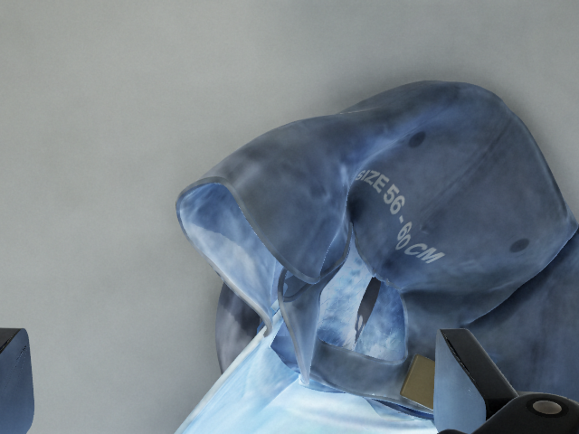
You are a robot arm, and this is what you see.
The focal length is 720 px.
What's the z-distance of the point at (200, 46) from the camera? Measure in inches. Approximately 11.2 inches.
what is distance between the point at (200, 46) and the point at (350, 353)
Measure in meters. 0.142 meters or so.
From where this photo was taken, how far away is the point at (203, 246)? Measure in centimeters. That's 24.4 centimeters.
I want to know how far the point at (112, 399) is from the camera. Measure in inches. I'd say 12.6 inches.
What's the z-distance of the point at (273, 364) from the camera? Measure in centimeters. The point at (273, 364) sits about 27.9 centimeters away.
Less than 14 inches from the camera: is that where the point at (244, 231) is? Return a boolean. true
